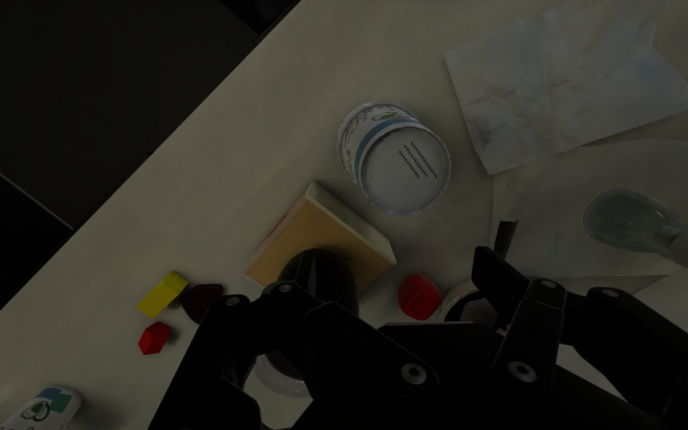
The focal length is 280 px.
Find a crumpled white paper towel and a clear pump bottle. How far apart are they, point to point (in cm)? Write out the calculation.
Crumpled white paper towel: at (581, 79), depth: about 31.8 cm
Clear pump bottle: at (643, 218), depth: about 31.6 cm
Gap in the image plane: about 17.0 cm
Depth gap = 31.8 - 31.6 = 0.2 cm
Total distance = sqrt(gap in the image plane^2 + depth gap^2) = sqrt(17.0^2 + 0.2^2) = 17.0 cm
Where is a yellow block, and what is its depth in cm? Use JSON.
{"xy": [154, 302], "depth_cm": 38.4}
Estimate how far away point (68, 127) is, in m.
1.089
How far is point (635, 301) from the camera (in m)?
0.099
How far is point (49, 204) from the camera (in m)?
1.200
